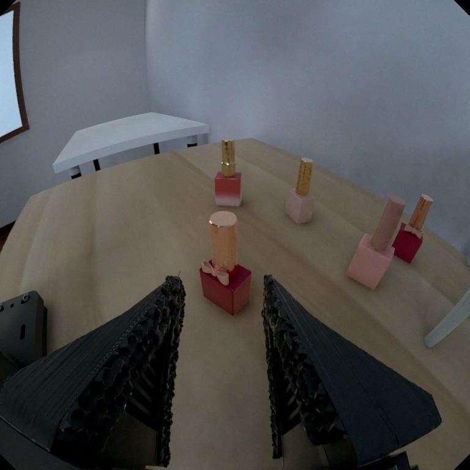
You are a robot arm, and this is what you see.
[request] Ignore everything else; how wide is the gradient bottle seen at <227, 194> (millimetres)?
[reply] Approx. 33 mm
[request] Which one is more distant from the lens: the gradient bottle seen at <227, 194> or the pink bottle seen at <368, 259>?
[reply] The gradient bottle
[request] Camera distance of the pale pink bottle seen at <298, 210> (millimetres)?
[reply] Approx. 241 mm
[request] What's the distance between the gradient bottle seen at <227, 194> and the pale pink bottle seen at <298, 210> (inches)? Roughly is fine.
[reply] Approx. 4 in
